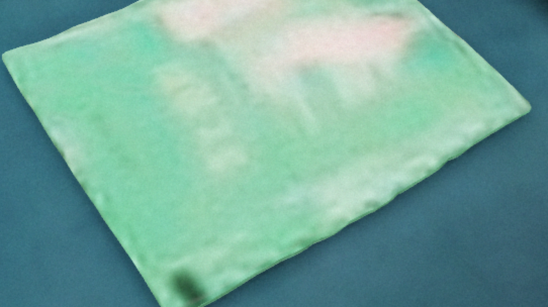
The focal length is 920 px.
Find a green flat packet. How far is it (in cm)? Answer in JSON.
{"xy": [314, 54], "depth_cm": 22.9}
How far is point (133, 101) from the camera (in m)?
0.220
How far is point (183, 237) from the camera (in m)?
0.198
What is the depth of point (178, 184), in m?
0.206
